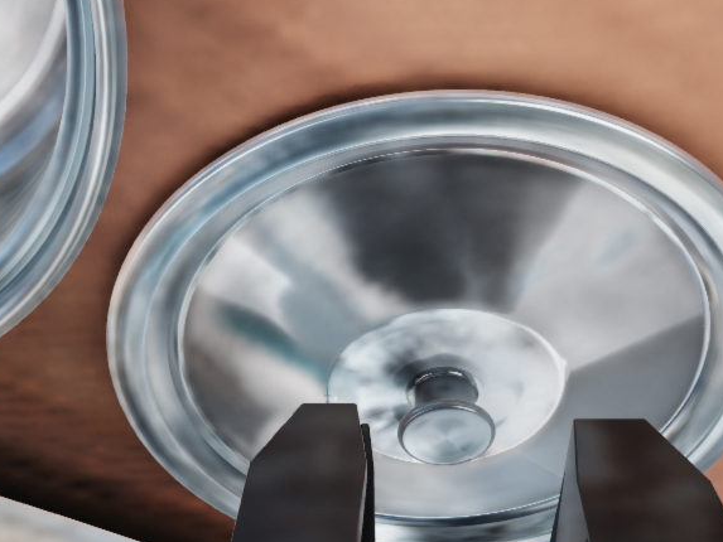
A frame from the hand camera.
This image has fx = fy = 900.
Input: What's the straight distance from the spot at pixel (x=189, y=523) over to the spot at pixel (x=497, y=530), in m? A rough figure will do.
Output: 0.06 m
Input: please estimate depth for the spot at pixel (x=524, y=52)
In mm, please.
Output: 104 mm
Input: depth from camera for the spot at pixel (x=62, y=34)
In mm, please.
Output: 102 mm
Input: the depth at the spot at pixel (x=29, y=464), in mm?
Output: 157 mm
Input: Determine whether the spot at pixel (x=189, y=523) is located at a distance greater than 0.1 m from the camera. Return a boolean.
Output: true
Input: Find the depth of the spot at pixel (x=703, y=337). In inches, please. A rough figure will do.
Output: 5 in
